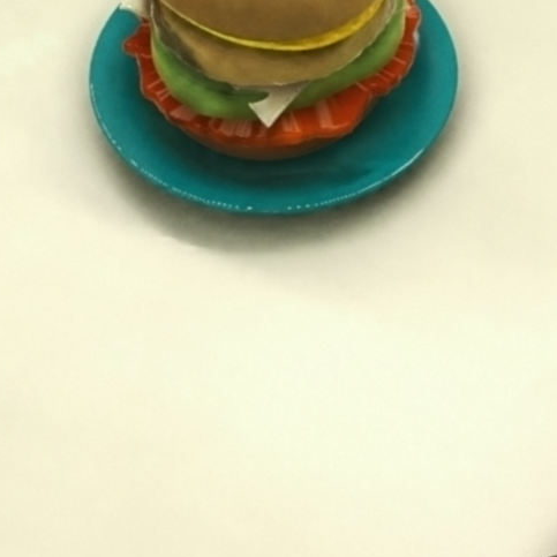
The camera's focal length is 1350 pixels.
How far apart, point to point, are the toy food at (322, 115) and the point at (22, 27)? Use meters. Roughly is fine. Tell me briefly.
About 0.10 m, straight-line.
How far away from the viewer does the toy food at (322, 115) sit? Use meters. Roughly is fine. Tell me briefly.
It's 0.34 m away.
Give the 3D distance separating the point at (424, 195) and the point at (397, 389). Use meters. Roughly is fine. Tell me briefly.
The distance is about 0.06 m.
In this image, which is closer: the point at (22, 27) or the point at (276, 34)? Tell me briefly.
I'd say the point at (276, 34).
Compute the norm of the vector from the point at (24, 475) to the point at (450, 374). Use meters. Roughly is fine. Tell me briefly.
approx 0.10 m
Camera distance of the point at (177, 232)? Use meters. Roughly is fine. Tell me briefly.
0.35 m, roughly.
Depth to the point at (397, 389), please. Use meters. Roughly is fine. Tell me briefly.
It's roughly 0.32 m from the lens.
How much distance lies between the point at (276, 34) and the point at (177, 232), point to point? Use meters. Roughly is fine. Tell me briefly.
0.06 m or so.
